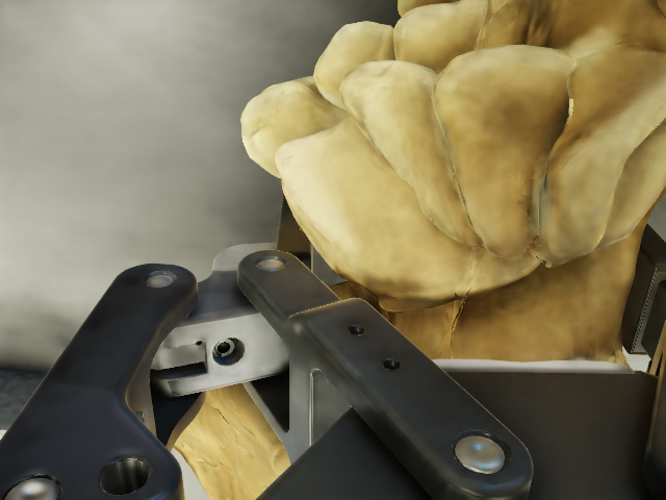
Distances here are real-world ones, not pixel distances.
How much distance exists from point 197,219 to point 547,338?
10.7 cm

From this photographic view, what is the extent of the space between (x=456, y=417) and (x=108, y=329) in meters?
0.05

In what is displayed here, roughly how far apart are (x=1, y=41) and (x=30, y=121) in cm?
2.1

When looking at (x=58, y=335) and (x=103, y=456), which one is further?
(x=58, y=335)

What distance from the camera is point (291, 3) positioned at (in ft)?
0.55

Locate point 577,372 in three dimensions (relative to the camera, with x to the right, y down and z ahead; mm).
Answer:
(37, 18, 103)

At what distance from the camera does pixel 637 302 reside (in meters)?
0.14

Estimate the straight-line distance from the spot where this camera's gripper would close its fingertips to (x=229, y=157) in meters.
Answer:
0.06

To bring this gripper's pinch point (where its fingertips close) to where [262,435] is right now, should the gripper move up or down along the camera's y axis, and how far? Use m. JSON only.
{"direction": "down", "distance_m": 0.049}

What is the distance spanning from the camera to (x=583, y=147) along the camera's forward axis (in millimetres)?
94

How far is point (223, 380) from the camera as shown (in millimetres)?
125

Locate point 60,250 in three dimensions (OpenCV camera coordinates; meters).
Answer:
(-0.079, 0.000, 0.201)

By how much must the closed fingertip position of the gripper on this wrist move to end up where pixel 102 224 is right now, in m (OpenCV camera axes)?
(-0.094, 0.001, 0.022)

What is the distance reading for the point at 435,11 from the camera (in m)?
0.13

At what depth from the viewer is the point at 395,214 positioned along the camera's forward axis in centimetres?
11.4

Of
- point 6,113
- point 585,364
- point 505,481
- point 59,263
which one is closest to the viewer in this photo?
point 505,481

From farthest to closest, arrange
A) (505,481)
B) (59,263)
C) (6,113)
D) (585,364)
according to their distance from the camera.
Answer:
(59,263), (6,113), (585,364), (505,481)

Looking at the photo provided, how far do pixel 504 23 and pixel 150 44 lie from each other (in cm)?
9.1

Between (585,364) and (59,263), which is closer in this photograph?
(585,364)

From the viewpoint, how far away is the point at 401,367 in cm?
9.1

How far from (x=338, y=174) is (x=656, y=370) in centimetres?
6.1

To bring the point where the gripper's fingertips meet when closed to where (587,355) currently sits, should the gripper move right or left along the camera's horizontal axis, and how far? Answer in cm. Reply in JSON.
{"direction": "right", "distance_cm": 2.0}

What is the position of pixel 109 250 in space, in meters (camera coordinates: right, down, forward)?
(-0.065, 0.000, 0.201)

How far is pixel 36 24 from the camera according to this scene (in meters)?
0.17

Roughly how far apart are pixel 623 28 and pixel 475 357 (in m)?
0.06

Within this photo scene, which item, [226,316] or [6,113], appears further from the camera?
[6,113]

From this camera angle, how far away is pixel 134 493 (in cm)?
7.6
